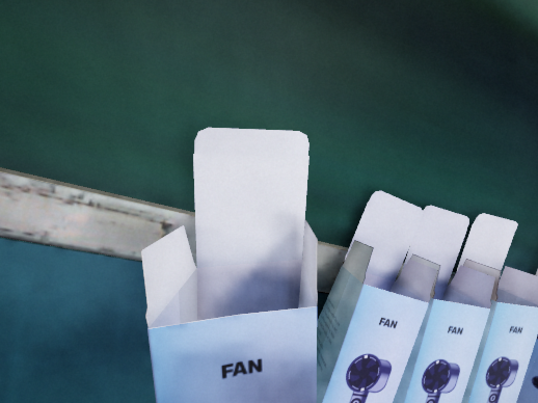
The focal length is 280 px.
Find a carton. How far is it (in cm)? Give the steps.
Pixel: (265, 315)
Edge pixels: (146, 300), (317, 300)
Size in the image = 317 - 146 = 171 px
Actual size ≈ 6.7 cm
Distance from the camera = focal length · actual size / size in the image = 280 · 6.7 / 171 = 11.0 cm
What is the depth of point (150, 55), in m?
0.182
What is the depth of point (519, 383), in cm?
24.2
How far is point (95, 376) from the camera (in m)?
0.200
